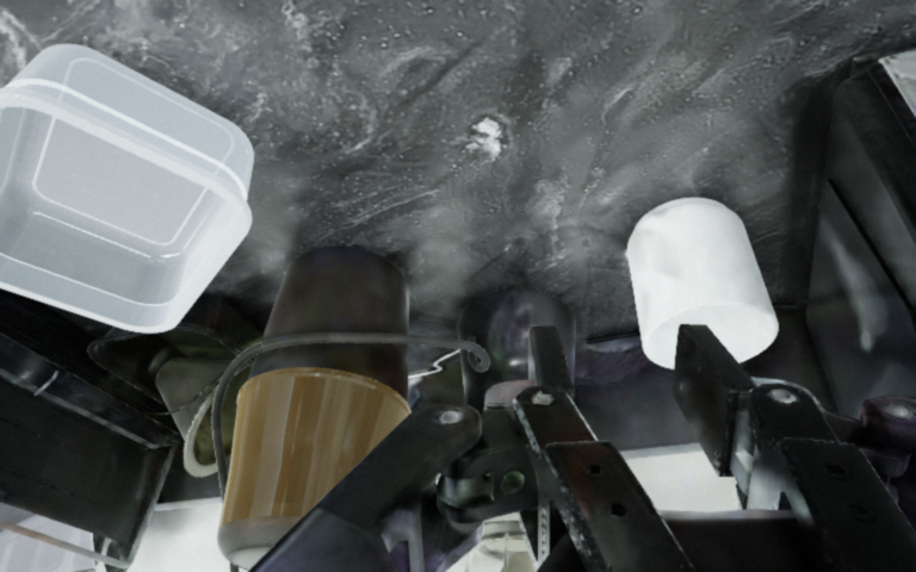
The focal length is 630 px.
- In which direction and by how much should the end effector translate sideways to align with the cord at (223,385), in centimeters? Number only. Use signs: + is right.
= -20.4
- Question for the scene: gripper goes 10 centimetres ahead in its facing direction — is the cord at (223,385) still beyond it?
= yep
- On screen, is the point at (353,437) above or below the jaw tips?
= below
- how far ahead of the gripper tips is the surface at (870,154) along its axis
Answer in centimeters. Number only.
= 15.0
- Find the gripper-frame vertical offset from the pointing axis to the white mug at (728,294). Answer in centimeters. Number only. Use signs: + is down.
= 4.8
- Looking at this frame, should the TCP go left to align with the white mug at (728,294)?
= nope
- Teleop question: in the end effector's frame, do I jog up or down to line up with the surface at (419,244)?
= down
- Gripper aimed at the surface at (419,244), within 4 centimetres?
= nope
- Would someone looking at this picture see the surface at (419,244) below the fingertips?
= nope
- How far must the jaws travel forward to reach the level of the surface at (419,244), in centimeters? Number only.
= 28.3
